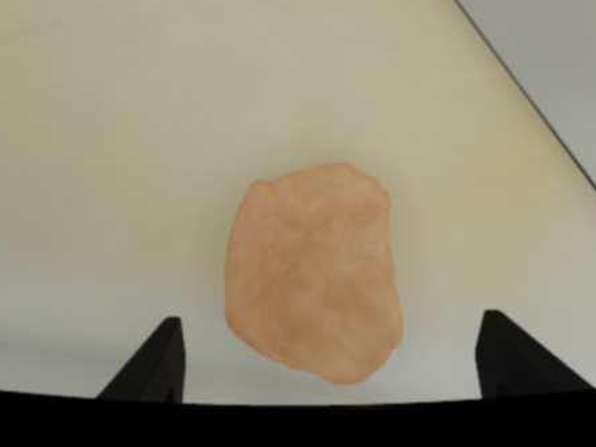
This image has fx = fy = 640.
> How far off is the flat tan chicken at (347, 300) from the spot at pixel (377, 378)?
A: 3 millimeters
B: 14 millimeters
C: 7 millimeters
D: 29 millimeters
D
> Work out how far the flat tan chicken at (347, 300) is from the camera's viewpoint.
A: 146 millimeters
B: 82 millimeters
A
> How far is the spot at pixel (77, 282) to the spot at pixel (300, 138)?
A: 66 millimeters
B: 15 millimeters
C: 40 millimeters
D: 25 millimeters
A
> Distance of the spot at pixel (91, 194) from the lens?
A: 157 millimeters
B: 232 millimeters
A
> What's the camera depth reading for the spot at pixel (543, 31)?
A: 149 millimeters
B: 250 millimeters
A
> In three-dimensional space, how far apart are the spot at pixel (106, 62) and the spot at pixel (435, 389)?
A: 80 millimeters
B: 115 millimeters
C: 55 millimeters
B
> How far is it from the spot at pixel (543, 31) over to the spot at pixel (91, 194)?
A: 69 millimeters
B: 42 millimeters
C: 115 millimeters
C
